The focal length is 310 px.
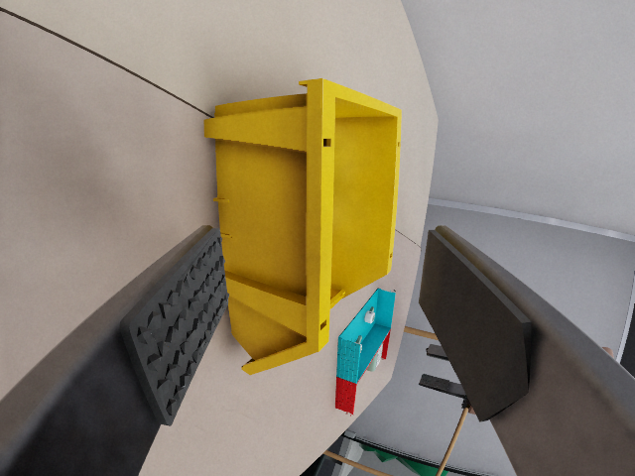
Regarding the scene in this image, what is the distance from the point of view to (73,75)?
84 mm

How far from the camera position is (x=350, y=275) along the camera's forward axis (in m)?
0.25

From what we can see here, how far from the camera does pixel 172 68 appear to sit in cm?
12.6

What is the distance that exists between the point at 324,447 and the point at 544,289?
1.63 meters

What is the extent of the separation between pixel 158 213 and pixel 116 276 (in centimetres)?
3.7

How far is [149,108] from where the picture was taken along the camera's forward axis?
120mm

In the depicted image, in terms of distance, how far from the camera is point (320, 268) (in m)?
0.13

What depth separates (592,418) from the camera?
0.02 meters

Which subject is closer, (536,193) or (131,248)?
(131,248)

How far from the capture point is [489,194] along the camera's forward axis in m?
1.42

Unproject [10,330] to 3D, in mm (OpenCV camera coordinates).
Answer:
(-121, 37, 75)

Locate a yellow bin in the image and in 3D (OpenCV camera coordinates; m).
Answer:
(341, 187), at (0.018, -0.037, 0.230)

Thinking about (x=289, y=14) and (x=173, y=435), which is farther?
(x=289, y=14)

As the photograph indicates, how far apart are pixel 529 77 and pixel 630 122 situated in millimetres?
312

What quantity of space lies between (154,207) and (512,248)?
73.24 inches

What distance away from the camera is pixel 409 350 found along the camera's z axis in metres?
1.76

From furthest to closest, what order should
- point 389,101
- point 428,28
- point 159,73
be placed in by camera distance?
point 428,28 → point 389,101 → point 159,73

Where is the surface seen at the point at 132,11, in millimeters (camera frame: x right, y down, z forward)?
(-84, -103, 97)
